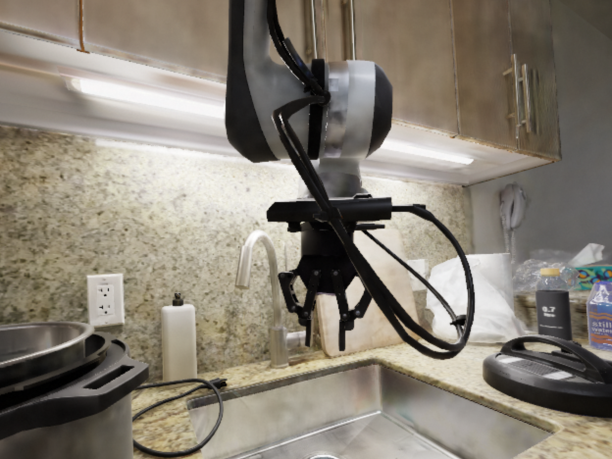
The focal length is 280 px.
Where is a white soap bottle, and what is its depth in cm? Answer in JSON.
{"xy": [179, 350], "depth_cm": 64.0}
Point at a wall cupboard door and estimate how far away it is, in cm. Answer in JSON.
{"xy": [474, 45], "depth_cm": 76.9}
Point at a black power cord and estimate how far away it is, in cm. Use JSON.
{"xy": [218, 383], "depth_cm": 61.5}
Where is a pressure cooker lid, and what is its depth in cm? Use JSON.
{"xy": [605, 390], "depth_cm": 45.8}
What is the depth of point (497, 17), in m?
0.824
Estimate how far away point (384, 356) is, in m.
0.791
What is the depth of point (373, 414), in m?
0.772
